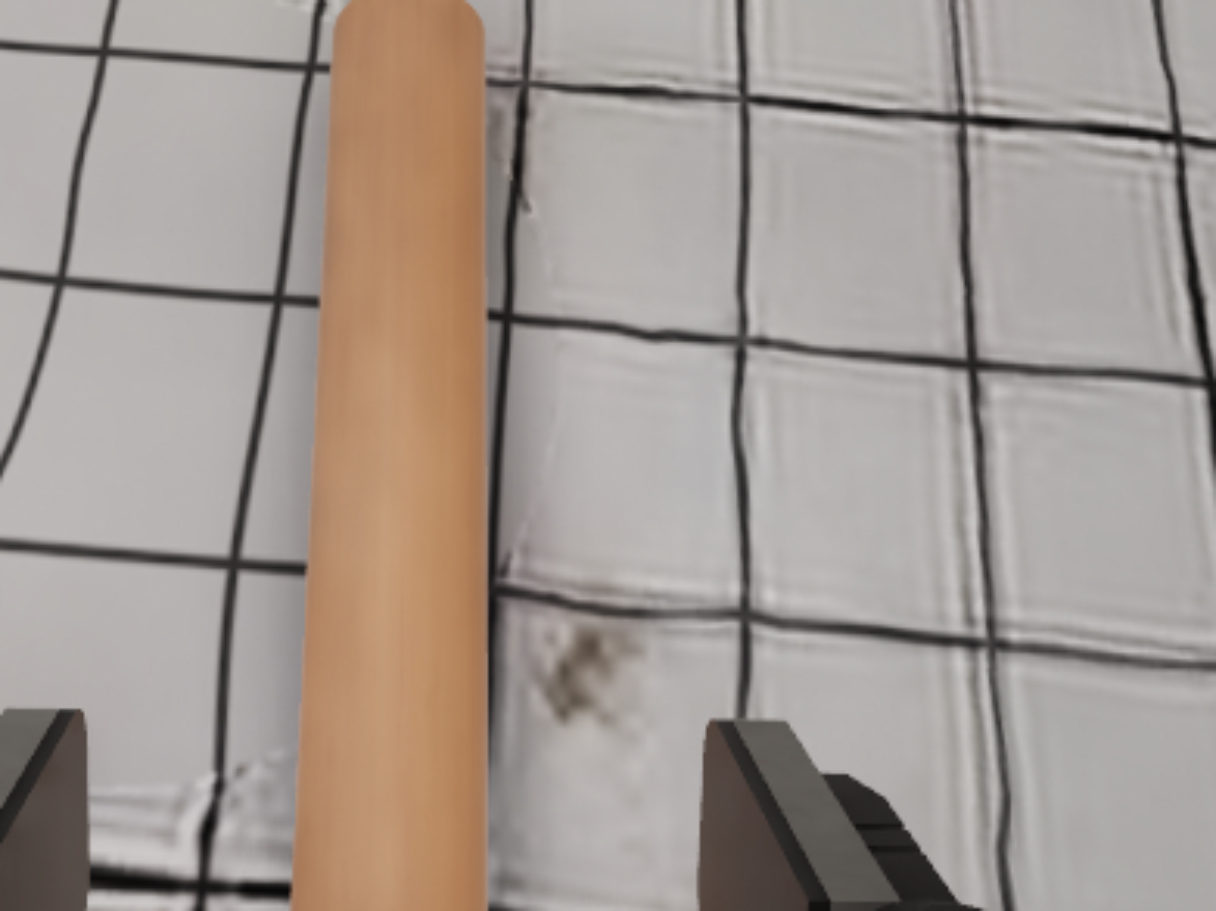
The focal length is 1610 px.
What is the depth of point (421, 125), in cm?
25.3
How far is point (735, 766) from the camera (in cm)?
13.8
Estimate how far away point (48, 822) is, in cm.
13.6
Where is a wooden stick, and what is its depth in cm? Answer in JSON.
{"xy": [415, 663], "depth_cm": 21.6}
